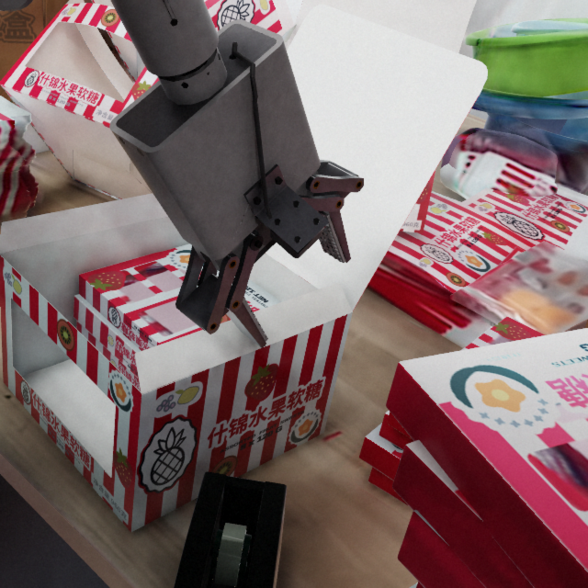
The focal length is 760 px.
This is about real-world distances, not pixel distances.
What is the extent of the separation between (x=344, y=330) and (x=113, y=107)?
0.390 metres

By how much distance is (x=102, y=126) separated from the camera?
833 millimetres

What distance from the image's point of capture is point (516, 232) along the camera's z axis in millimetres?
1028

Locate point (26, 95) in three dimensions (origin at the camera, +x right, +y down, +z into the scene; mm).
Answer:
(-309, -229, 876)

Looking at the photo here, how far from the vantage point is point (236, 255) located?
46.2cm

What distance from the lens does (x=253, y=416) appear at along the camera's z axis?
59.8cm

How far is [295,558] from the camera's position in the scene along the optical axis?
1.864ft

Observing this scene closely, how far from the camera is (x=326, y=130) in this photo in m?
0.677

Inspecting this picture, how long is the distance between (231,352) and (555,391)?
0.296 metres

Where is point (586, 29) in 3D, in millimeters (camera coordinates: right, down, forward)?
(410, -370, 1066)

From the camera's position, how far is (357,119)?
0.660 meters

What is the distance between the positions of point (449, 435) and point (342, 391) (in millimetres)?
492

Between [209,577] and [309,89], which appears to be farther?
[309,89]

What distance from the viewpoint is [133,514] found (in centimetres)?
55.2

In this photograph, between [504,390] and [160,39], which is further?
[160,39]

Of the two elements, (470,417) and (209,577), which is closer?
(470,417)

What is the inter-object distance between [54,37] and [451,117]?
0.559 m

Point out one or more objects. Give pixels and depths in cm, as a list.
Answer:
- snack box (449,504): 26.1 cm
- purple container (511,157): 117.5 cm
